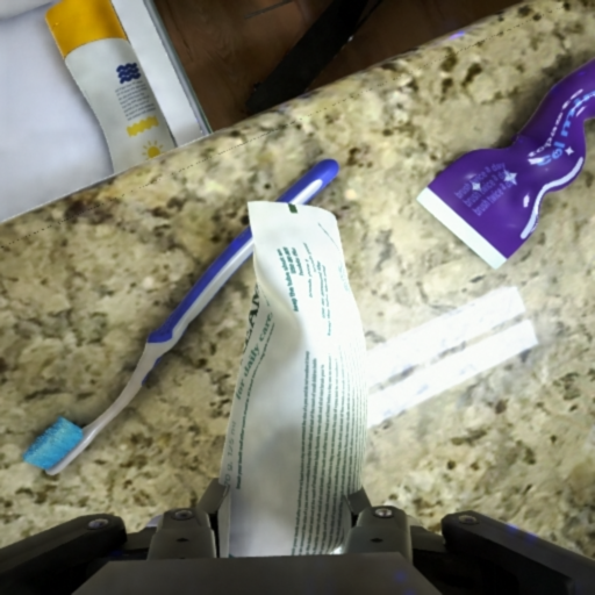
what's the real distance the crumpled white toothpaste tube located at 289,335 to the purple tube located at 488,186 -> About 0.14 meters.
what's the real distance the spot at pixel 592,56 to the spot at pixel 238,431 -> About 0.24 meters.
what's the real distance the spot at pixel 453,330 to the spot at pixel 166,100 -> About 0.20 meters.
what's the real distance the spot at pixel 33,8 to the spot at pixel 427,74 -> About 0.26 meters.
